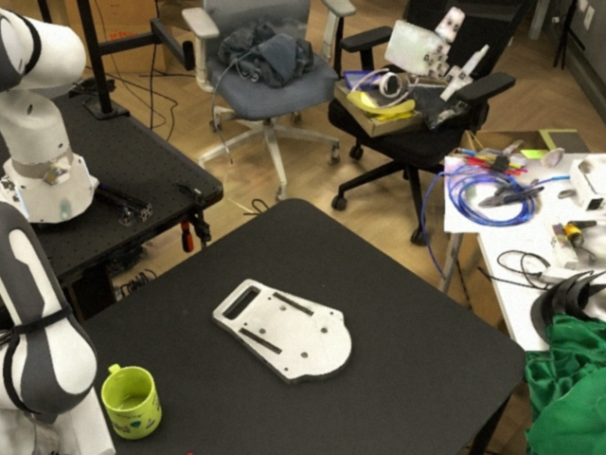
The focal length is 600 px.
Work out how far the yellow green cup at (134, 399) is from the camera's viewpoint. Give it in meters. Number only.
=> 1.09
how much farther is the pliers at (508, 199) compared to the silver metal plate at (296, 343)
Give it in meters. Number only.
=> 0.37
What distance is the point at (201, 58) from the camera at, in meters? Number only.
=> 2.37
